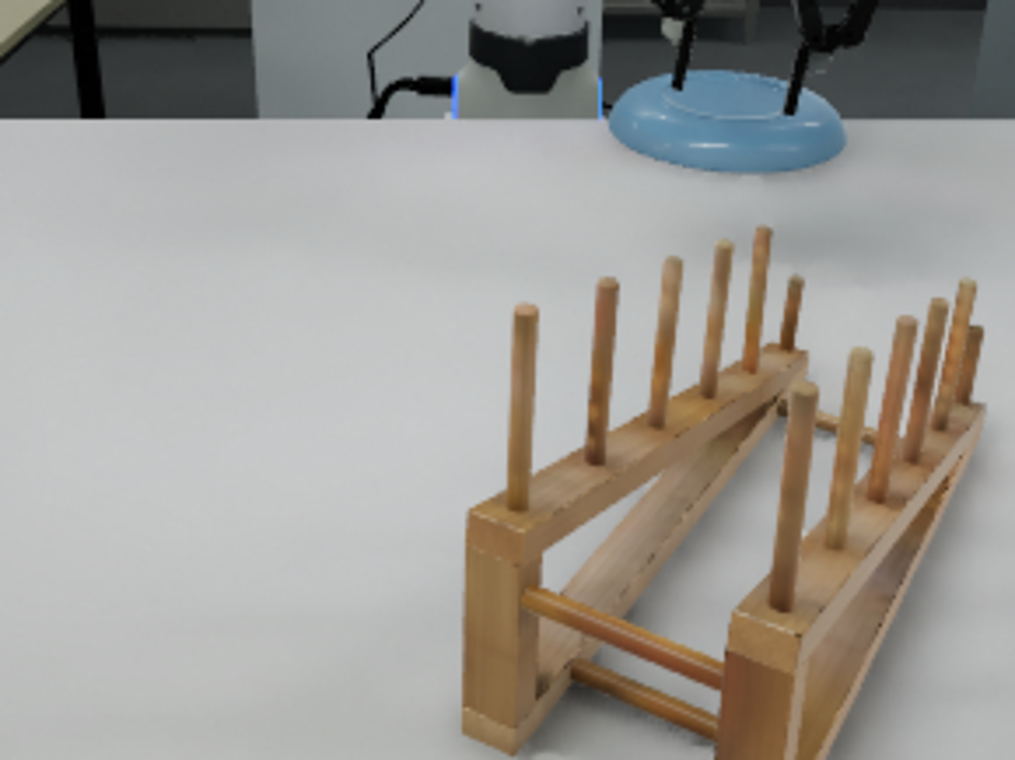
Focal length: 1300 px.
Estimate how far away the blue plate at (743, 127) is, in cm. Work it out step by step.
Real size ~ 19.0 cm
Edges: (612, 111), (846, 132)
Apparent size = sqrt((846 - 612)**2 + (132 - 111)**2) = 235 px
Distance = focal length * real size / apparent size = 1300 * 19.0 / 235 = 105.1 cm
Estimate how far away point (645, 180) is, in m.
0.977
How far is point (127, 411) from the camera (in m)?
0.658
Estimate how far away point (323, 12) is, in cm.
200.5
